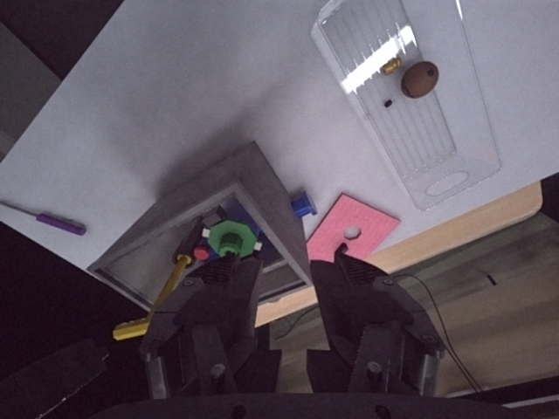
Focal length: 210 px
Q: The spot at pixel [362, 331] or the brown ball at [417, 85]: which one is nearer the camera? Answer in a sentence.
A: Of the spot at pixel [362, 331] and the brown ball at [417, 85], the one in front from the camera's view is the spot at pixel [362, 331].
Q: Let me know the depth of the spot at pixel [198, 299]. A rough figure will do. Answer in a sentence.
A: Relative to the camera, the spot at pixel [198, 299] sits at a depth of 9 cm.
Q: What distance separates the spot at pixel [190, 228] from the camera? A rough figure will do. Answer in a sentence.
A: The z-distance from the camera to the spot at pixel [190, 228] is 34 cm.
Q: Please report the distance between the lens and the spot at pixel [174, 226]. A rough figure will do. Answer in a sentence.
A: The camera is separated from the spot at pixel [174, 226] by 21 cm.
